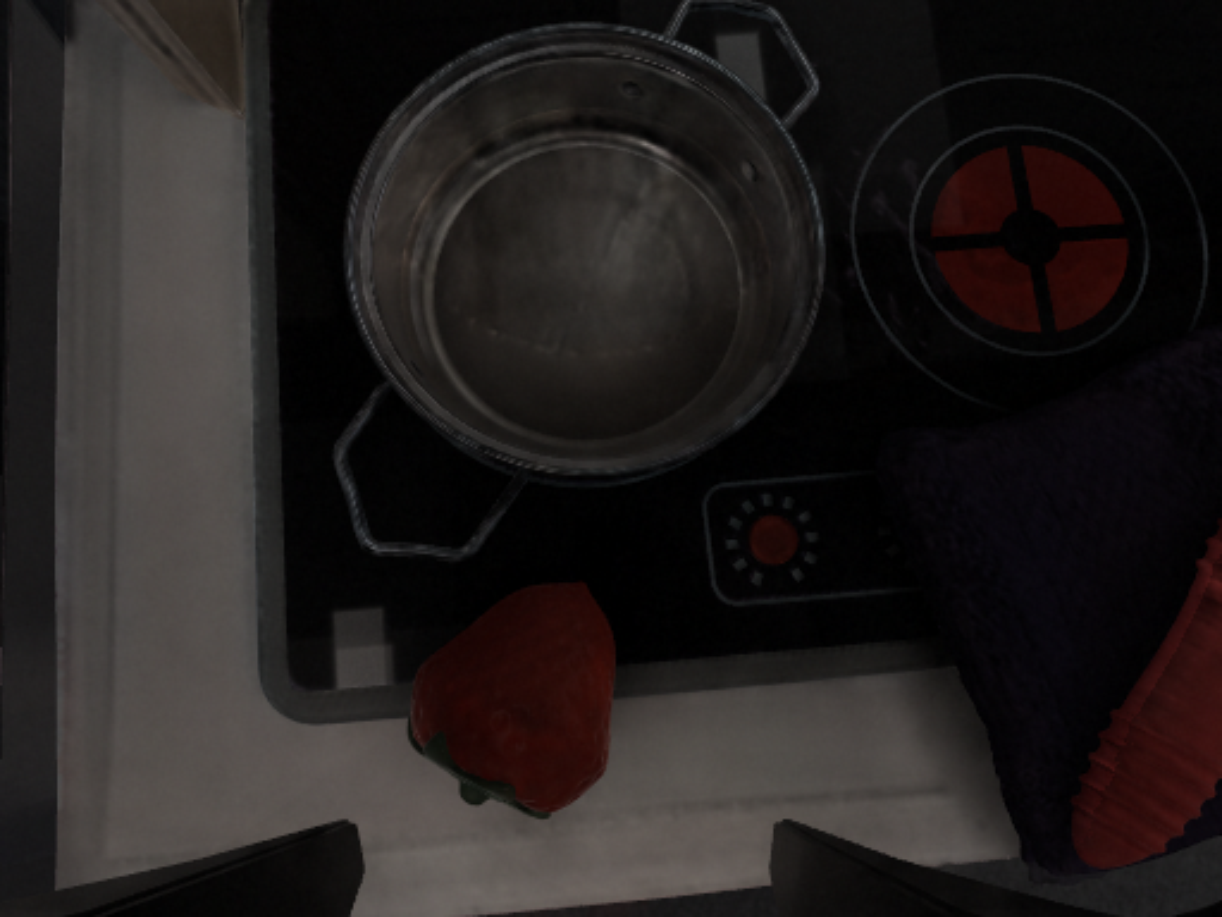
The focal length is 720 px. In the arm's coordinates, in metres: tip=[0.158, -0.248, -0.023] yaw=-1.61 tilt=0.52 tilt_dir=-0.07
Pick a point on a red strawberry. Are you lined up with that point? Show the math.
Red strawberry: pixel (538, 645)
Where the gripper would land: (570, 802)
Gap right in the picture ≈ -0.006 m
Gap up in the picture ≈ 0.030 m
Picture right, in the arm's axes = (cos(yaw), sin(yaw)) = (cos(-1.61), sin(-1.61)) = (-0.039, -0.999)
Picture up, in the arm's axes = (-sin(yaw), cos(yaw)) = (0.999, -0.039)
Move = gap right · picture right + gap up · picture up = -0.006 · (-0.039, -0.999) + 0.030 · (0.999, -0.039) = (0.030, 0.005) m
Target = tip + move = (0.158, -0.248) + (0.030, 0.005) = (0.188, -0.243) m
Distance to move = √(0.030² + 0.005²) = 0.030 m
Lined up (within 0.02 m)? 0.030 ≥ 0.02, so no
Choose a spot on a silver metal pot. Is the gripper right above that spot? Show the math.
Silver metal pot: pixel (640, 182)
Where the gripper would land: (570, 802)
Gap right in the picture ≈ 0.015 m
Gap up in the picture ≈ 0.141 m
Picture right, in the arm's axes = (cos(yaw), sin(yaw)) = (cos(-1.61), sin(-1.61)) = (-0.039, -0.999)
Picture up, in the arm's axes = (-sin(yaw), cos(yaw)) = (0.999, -0.039)
Move = gap right · picture right + gap up · picture up = 0.015 · (-0.039, -0.999) + 0.141 · (0.999, -0.039) = (0.140, -0.020) m
Target = tip + move = (0.158, -0.248) + (0.140, -0.020) = (0.298, -0.268) m
Distance to move = √(0.140² + (-0.020)²) = 0.141 m
Lined up (within 0.02 m)? 0.141 ≥ 0.02, so no
